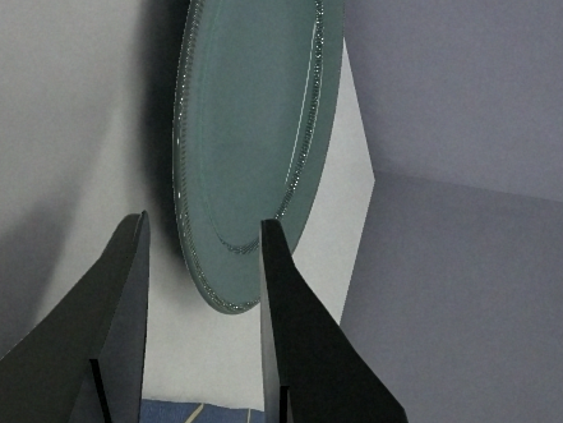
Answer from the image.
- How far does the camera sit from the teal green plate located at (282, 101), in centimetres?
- 36.5 centimeters.
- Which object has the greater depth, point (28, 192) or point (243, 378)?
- Point (243, 378).
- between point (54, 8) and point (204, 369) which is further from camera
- Point (204, 369).
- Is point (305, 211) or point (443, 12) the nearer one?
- Point (305, 211).
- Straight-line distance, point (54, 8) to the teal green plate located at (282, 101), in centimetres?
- 20.3 centimeters.
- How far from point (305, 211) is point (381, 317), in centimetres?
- 38.6 centimeters.
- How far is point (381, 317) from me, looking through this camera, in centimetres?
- 75.1 centimeters.
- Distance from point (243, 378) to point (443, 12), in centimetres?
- 30.3 centimeters.
